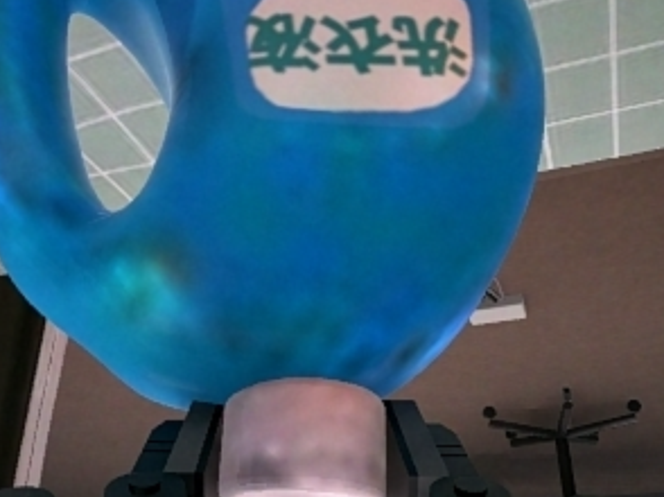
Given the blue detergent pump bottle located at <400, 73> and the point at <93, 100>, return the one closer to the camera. the blue detergent pump bottle located at <400, 73>
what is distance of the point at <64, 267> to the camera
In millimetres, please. ~146 millimetres
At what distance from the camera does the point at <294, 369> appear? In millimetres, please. ~137 millimetres
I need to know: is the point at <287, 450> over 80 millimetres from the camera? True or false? true
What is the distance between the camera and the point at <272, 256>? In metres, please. ~0.134 metres
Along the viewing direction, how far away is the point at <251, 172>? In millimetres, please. ~138 millimetres
